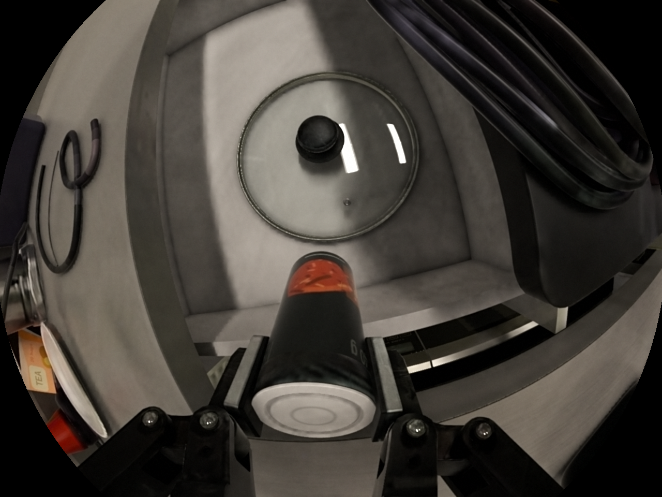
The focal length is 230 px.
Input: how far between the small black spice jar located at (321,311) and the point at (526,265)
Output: 8.2 cm
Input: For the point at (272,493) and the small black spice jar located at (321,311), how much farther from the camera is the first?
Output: 4.8 cm
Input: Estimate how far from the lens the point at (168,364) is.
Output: 12.5 cm
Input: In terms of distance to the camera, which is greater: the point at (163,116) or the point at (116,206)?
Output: The point at (163,116)
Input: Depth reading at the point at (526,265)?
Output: 6.6 cm
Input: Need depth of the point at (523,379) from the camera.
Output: 10.5 cm
